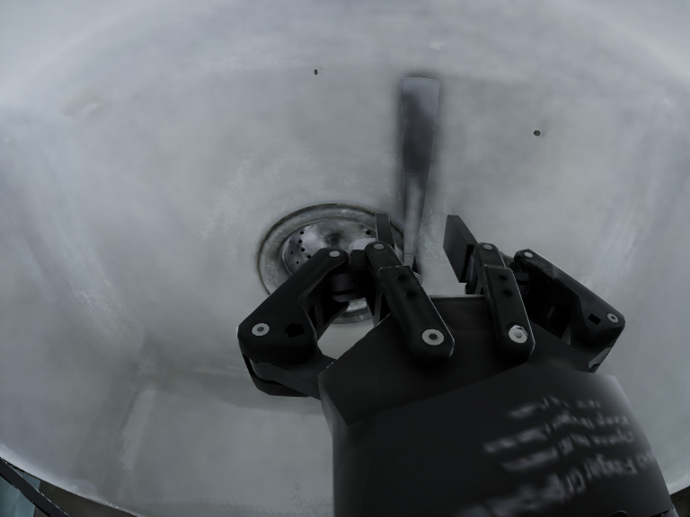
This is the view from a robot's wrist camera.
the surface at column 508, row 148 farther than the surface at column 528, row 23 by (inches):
2.3
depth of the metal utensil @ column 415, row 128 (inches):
5.5
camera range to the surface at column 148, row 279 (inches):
8.8
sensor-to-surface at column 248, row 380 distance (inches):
11.6
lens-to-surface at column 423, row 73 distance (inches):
4.9
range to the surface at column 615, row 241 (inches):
6.5
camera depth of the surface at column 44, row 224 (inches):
6.3
